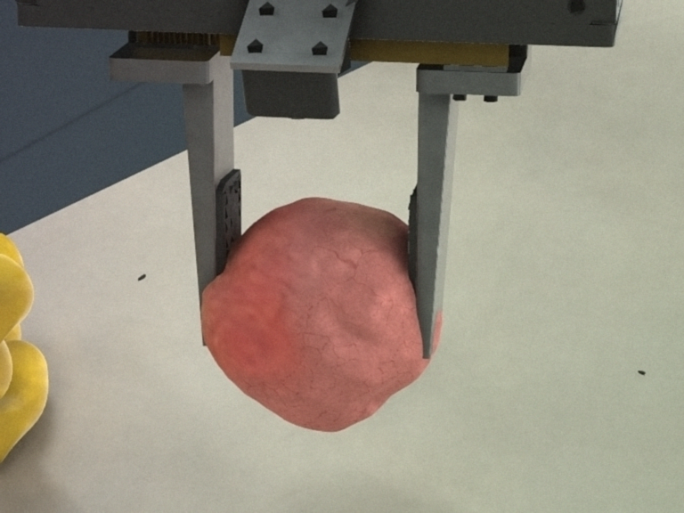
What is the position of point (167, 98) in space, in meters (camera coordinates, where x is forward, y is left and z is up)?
(2.295, 0.179, 0.163)

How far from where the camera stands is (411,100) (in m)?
0.815

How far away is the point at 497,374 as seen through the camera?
27.07 inches

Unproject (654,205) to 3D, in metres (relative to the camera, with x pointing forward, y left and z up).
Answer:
(0.755, -0.106, 0.017)

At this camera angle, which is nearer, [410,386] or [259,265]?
[259,265]

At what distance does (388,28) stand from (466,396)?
5.99 inches

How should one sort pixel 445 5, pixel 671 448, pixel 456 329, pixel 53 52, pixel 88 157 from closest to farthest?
pixel 445 5 → pixel 671 448 → pixel 456 329 → pixel 88 157 → pixel 53 52

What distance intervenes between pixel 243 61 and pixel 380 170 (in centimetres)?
24.0

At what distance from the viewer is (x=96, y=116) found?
7.465ft

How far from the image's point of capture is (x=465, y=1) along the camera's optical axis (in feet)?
1.849

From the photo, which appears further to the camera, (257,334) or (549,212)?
(549,212)

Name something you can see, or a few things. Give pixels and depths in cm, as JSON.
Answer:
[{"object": "pink lumpy fruit", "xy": [337, 297], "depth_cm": 58.7}]

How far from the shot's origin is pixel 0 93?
232.0cm

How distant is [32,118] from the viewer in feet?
7.476

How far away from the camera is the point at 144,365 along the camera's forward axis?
0.700 m

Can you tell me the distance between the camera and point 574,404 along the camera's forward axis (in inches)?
26.55

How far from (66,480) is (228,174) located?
0.366ft

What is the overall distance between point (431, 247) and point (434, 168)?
0.022m
